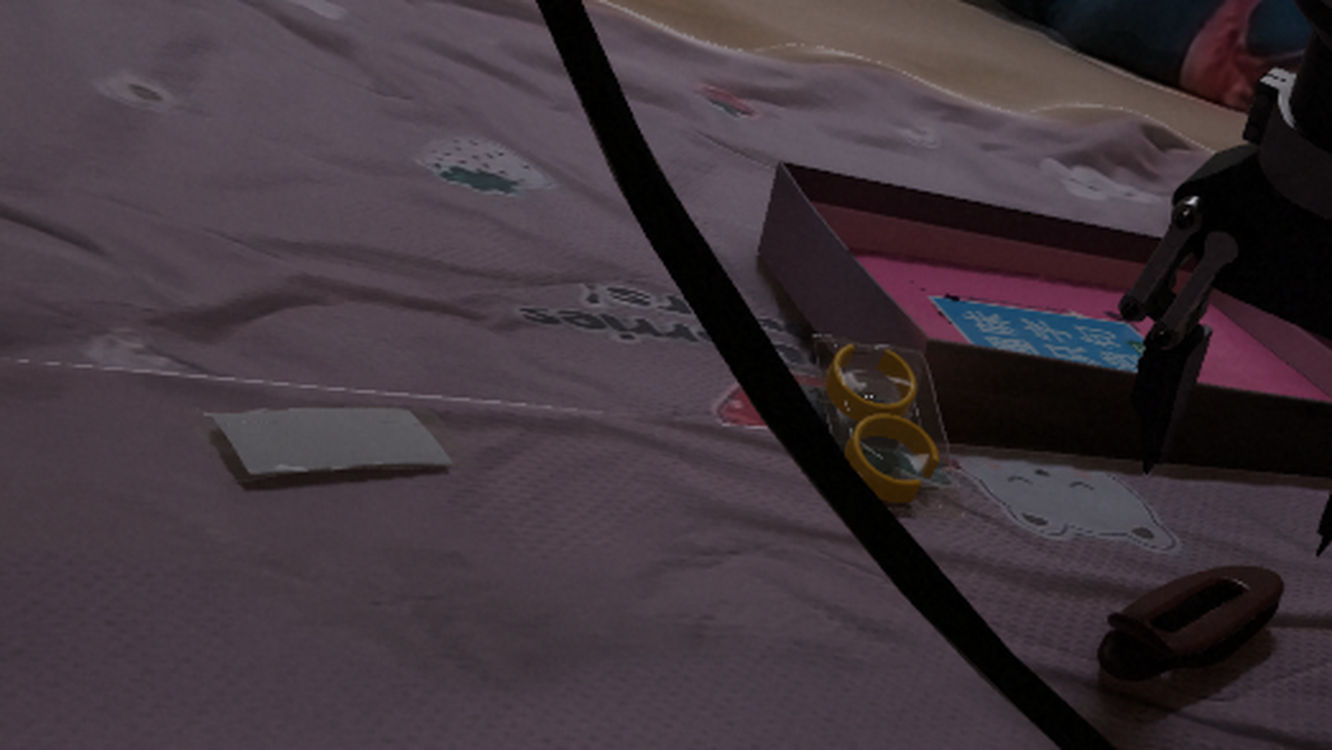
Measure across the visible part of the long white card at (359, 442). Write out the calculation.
True size ~ 8.6 cm
Endpoints: (206, 446), (456, 441)
Apparent size = sqrt((456 - 206)**2 + (446 - 441)**2) = 250 px
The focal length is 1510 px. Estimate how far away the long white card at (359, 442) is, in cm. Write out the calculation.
Depth = focal length * true size / apparent size = 1510 * 8.6 / 250 = 51.9 cm
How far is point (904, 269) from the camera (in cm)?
86.2
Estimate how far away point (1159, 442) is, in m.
0.516
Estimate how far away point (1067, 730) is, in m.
0.178
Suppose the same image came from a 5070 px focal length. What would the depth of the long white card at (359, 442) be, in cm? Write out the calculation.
Depth = focal length * true size / apparent size = 5070 * 8.6 / 250 = 174.4 cm
